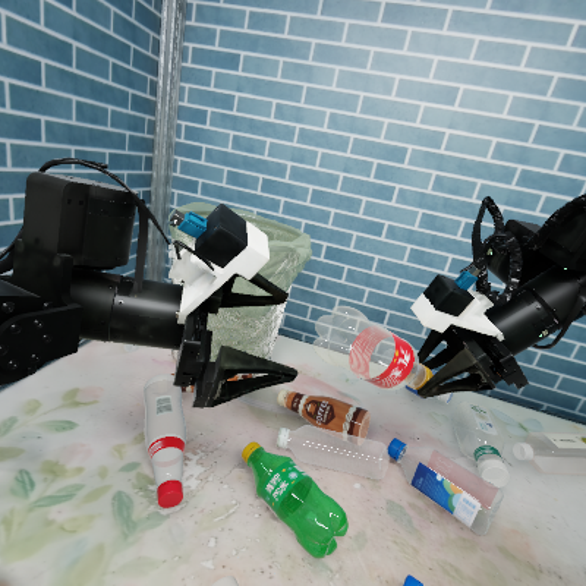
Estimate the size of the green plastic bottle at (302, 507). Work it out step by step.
True size ~ 14.6 cm
Edge pixels: (250, 455), (336, 541)
Size in the image = sqrt((336 - 250)**2 + (541 - 455)**2) = 122 px
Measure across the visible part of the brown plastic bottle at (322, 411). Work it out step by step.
True size ~ 14.8 cm
Edge pixels: (284, 402), (369, 423)
Size in the image = sqrt((369 - 284)**2 + (423 - 402)**2) = 88 px
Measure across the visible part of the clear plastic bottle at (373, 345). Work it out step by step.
True size ~ 5.8 cm
Edge pixels: (357, 377), (383, 326)
Size in the image = sqrt((383 - 357)**2 + (377 - 326)**2) = 57 px
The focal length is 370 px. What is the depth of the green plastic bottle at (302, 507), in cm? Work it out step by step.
Depth = focal length * true size / size in the image = 370 * 14.6 / 122 = 44.3 cm
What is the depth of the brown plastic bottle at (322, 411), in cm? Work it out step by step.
Depth = focal length * true size / size in the image = 370 * 14.8 / 88 = 62.2 cm
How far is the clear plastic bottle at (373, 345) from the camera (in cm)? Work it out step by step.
Depth = focal length * true size / size in the image = 370 * 5.8 / 57 = 37.6 cm
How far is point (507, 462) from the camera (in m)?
0.656
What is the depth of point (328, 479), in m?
0.544
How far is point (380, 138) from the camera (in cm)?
79.2
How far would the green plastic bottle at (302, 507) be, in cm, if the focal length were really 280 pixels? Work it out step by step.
Depth = focal length * true size / size in the image = 280 * 14.6 / 122 = 33.5 cm
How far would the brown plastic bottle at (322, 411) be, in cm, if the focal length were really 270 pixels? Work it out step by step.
Depth = focal length * true size / size in the image = 270 * 14.8 / 88 = 45.4 cm
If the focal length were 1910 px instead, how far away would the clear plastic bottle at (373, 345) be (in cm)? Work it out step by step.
Depth = focal length * true size / size in the image = 1910 * 5.8 / 57 = 194.4 cm
